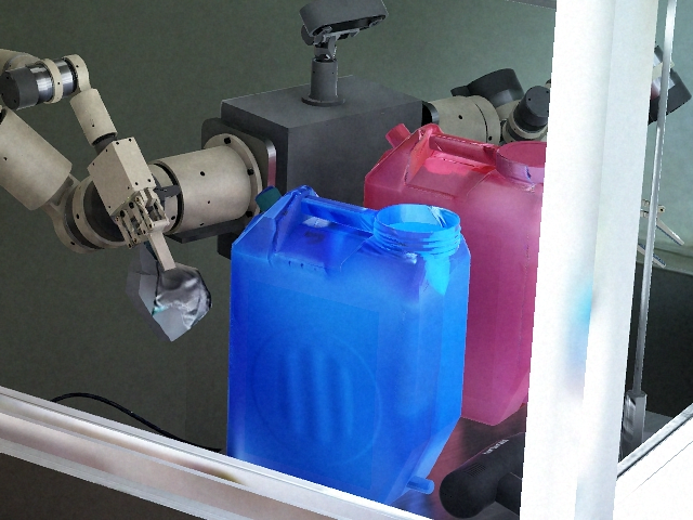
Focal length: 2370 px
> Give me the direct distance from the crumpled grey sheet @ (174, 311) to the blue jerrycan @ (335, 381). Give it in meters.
0.27 metres.
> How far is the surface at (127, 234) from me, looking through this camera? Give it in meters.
3.40 metres.
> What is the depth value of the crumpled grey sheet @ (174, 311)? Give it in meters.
3.37 metres.
